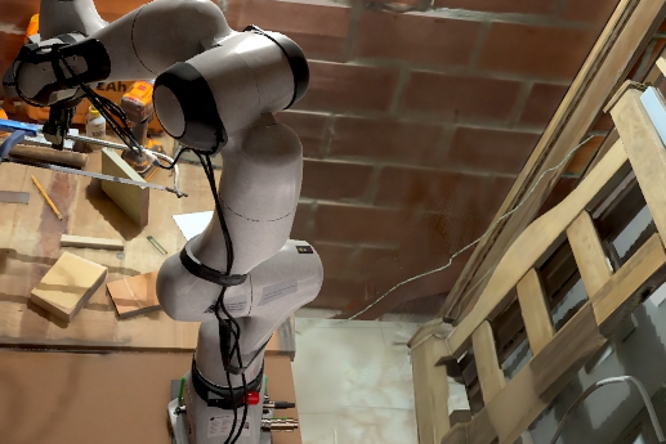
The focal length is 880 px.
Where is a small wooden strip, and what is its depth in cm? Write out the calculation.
Position in the image: (71, 240)
Endpoints: (60, 240), (123, 246)
Span in pixels = √((123 - 60)² + (246 - 240)²) = 63 px
True span ≈ 12.7 cm
Depth = focal length · true span / span in pixels = 880 · 12.7 / 63 = 177.4 cm
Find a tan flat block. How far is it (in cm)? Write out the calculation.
Position in the image: (84, 278)
Endpoints: (50, 269), (88, 300)
Span in pixels = √((88 - 50)² + (300 - 269)²) = 49 px
True span ≈ 9.9 cm
Depth = focal length · true span / span in pixels = 880 · 9.9 / 49 = 177.8 cm
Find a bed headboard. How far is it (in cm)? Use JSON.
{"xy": [441, 438], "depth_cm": 228.0}
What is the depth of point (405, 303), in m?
2.71
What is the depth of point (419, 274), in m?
2.63
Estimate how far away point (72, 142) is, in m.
2.01
